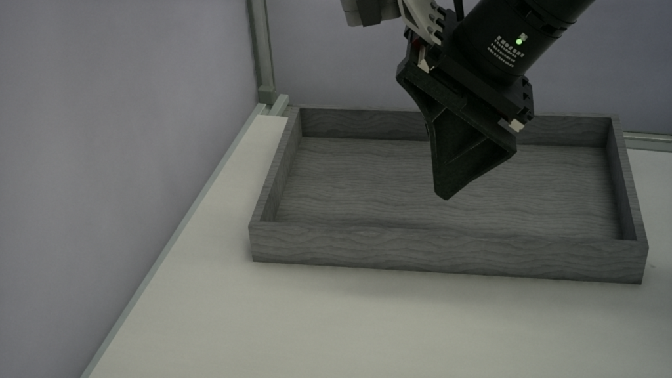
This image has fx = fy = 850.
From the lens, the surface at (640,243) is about 26.4 inches away.
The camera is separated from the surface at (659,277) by 27.4 inches.
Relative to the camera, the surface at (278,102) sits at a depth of 38.8 inches.
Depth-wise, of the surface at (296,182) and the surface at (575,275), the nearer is the surface at (575,275).
